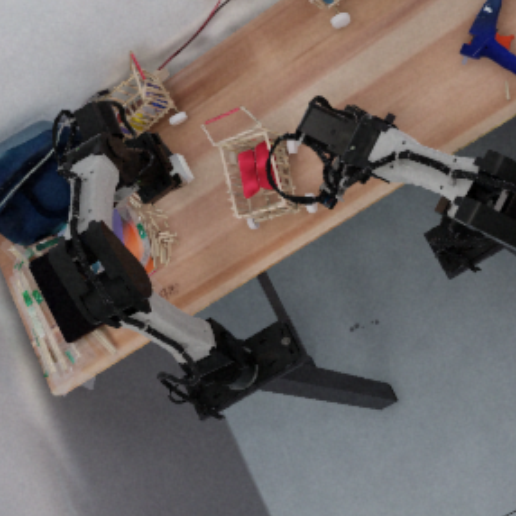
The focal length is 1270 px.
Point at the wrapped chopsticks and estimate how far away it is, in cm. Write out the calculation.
Position in the image: (31, 313)
Edge pixels: (14, 274), (56, 380)
Span in pixels = sqrt((56 - 14)^2 + (380 - 274)^2) = 114 px
Physical span: about 21.3 cm
Distance from the camera = focal length * physical span / span in pixels = 1270 * 21.3 / 114 = 237.3 cm
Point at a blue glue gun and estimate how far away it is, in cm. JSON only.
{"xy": [482, 38], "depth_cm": 191.2}
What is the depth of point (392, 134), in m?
1.632
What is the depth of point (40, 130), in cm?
212.4
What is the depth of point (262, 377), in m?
2.017
